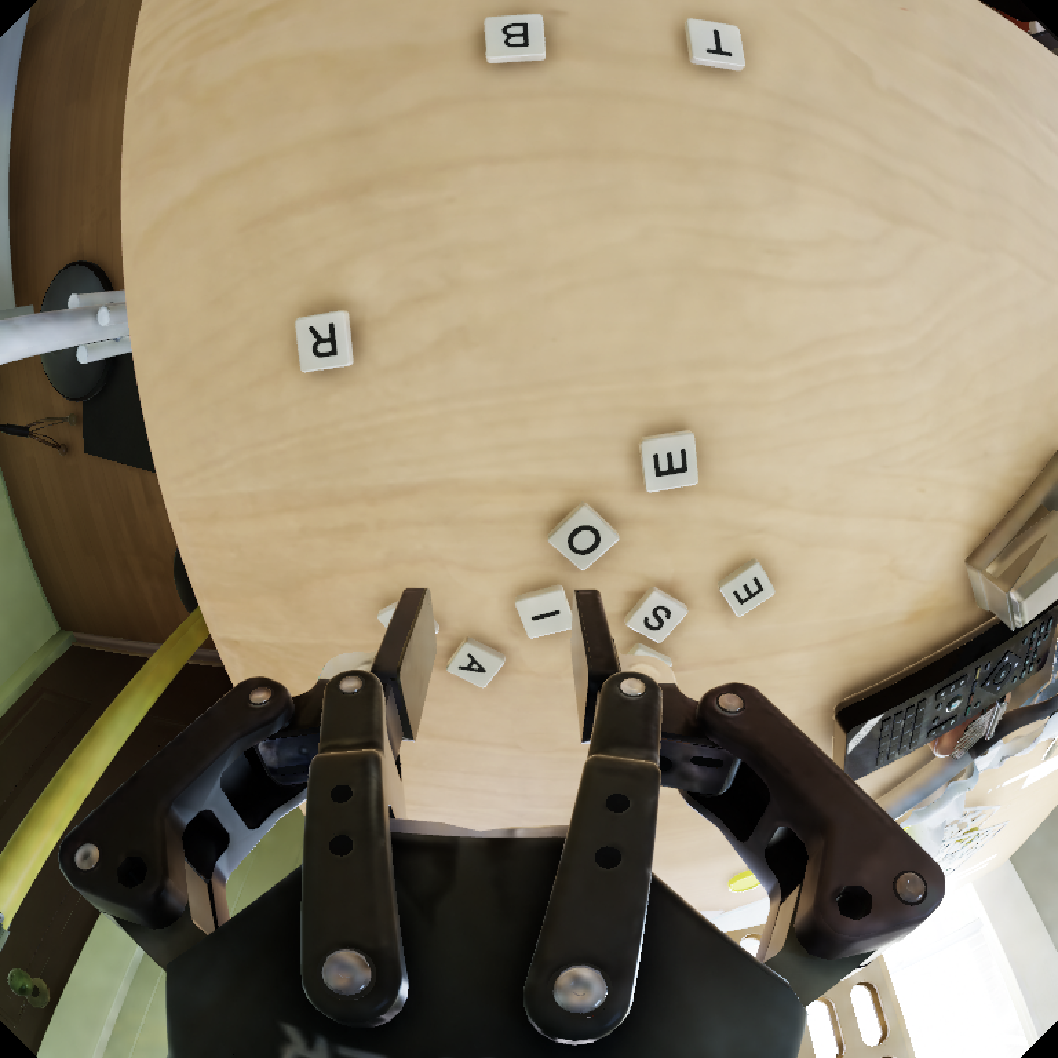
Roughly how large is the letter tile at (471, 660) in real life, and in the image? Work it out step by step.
Actual size ≈ 1.9 cm
Edge pixels: (454, 652), (495, 672)
Apparent size = √((495 - 454)² + (672 - 652)²) = 46 px
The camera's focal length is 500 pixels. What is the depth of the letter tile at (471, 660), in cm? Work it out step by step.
Distance = focal length · actual size / apparent size = 500 · 1.9 / 46 = 20.7 cm
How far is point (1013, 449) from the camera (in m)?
0.153
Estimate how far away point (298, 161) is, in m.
0.122
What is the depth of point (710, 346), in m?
0.147
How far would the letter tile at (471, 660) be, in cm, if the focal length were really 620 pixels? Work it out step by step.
Distance = focal length · actual size / apparent size = 620 · 1.9 / 46 = 25.6 cm
